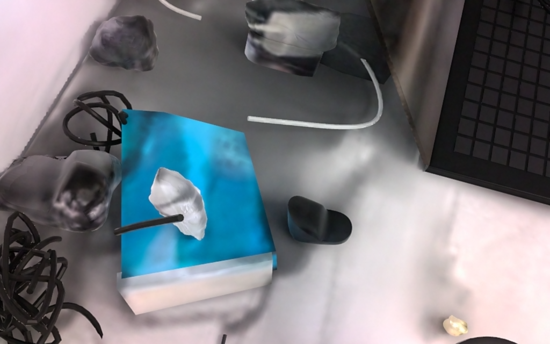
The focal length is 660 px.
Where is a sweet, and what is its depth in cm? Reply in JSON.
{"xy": [451, 327], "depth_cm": 55.8}
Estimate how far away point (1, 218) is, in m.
0.557
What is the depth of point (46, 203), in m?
0.541
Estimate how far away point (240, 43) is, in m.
0.683
